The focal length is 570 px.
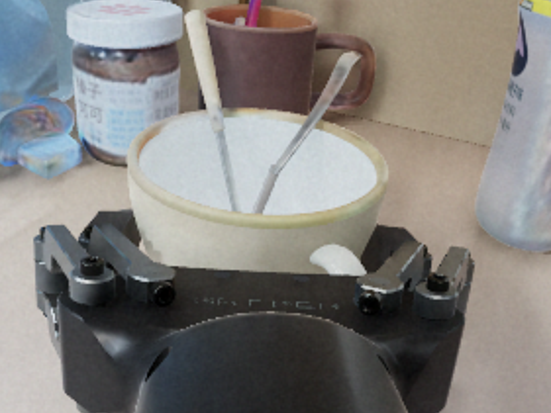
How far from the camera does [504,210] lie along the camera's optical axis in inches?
12.75

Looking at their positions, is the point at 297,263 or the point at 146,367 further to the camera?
the point at 297,263

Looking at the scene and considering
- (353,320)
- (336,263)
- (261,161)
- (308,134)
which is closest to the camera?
(353,320)

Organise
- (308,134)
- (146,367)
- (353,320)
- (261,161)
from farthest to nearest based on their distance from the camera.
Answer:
(261,161) > (308,134) > (353,320) > (146,367)

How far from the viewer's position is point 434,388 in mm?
122

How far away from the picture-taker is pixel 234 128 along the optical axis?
0.240 m

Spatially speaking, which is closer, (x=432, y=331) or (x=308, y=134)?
(x=432, y=331)

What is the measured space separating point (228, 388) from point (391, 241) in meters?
0.120

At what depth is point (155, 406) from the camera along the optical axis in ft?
0.264

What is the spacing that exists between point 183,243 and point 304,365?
0.319 ft

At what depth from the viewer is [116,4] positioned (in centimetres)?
37.6

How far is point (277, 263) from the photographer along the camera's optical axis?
170mm

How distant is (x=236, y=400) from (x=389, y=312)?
0.206ft

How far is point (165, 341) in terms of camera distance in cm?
10.1

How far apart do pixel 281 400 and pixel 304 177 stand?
177 millimetres

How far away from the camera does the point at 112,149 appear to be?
14.77 inches

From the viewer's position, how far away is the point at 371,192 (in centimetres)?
18.0

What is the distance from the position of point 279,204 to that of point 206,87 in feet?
0.199

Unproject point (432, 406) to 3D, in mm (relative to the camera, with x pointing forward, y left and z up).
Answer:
(124, -36, -47)

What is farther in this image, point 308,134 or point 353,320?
point 308,134

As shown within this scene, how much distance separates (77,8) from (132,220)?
229 mm

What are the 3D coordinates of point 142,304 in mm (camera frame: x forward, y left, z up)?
(122, 29, -22)

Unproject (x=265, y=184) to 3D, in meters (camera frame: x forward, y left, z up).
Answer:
(0.224, 0.004, 0.008)
